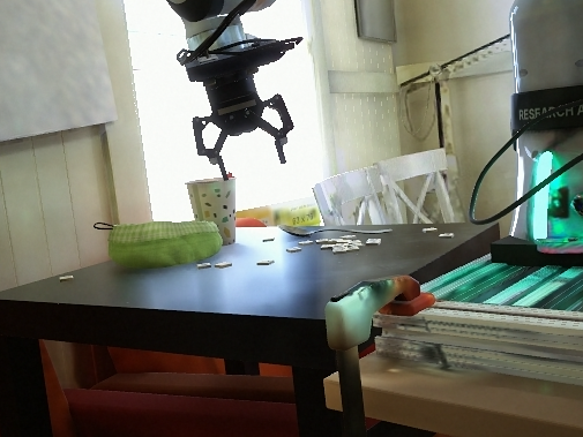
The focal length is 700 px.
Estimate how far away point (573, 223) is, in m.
0.62
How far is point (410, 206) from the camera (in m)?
2.75
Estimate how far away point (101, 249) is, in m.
1.51
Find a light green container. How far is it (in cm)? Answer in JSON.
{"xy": [178, 246], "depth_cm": 102.3}
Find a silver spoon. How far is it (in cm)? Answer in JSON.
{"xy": [301, 233], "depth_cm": 118.9}
